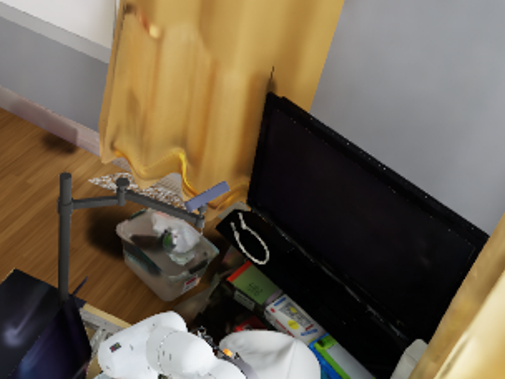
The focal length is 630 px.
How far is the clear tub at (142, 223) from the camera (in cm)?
321.6
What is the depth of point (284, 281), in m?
2.678
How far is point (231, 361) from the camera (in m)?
1.447
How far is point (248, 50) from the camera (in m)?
2.700
